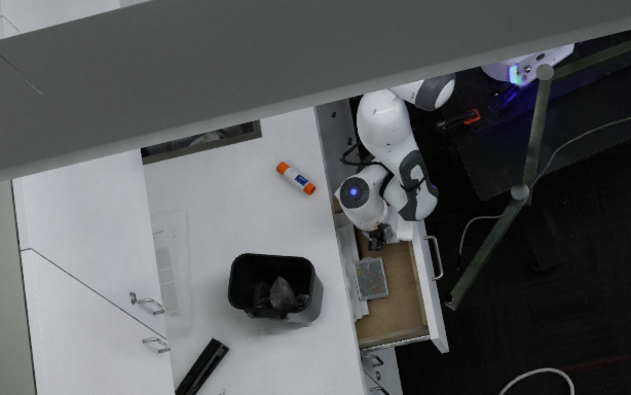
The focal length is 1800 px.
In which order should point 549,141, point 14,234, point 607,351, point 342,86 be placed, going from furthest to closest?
point 607,351, point 549,141, point 14,234, point 342,86

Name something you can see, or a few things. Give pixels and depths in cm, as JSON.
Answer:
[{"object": "printed sheet", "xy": [182, 244], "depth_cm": 423.8}, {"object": "black landfill bin", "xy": [304, 277], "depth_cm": 413.1}, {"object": "black stapler", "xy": [201, 373], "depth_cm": 410.1}]

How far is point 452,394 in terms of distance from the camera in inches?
192.00

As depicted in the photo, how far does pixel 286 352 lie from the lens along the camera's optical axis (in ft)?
13.48

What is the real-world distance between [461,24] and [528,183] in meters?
1.36

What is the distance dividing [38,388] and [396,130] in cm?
110.7

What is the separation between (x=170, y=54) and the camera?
2.45 meters

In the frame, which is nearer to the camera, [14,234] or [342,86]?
[342,86]

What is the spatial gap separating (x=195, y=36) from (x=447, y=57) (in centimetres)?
34.9

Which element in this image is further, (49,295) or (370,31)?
(49,295)

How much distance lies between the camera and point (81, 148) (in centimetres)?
244.4

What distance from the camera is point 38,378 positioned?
9.564 ft

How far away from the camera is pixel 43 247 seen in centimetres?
304.8

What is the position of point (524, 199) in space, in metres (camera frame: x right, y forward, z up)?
(0.421, 3.649, -0.003)

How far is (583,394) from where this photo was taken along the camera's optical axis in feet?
15.74

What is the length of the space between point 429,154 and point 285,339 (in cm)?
113.0

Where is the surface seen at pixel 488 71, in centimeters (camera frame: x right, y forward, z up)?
(40.0, 419.0, 29.1)

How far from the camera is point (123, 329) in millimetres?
3404
